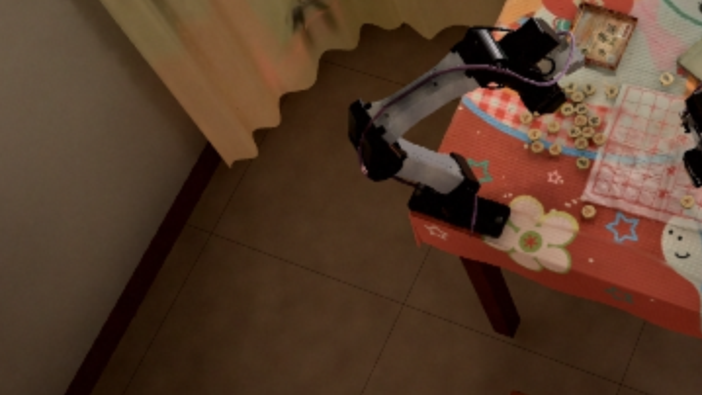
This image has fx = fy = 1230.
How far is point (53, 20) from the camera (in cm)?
269.8
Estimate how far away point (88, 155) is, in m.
2.95
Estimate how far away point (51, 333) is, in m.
3.02
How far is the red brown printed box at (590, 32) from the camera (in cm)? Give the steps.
Real span ≈ 12.9 cm
Edges: (569, 25), (627, 45)
Apparent span = √((627 - 569)² + (45 - 25)²) = 61 px
Distance from the camera = focal length · real span / apparent span = 1230 · 12.9 / 61 = 260.1 cm
